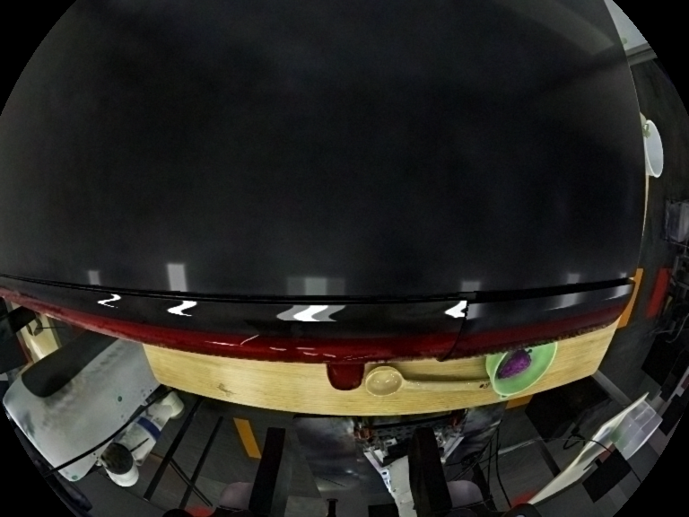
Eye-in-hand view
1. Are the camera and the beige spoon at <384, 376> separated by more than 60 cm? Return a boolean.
false
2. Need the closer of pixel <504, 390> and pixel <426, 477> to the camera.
pixel <426, 477>
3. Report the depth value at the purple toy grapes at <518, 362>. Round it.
38 cm
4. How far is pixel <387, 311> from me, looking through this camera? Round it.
6 cm
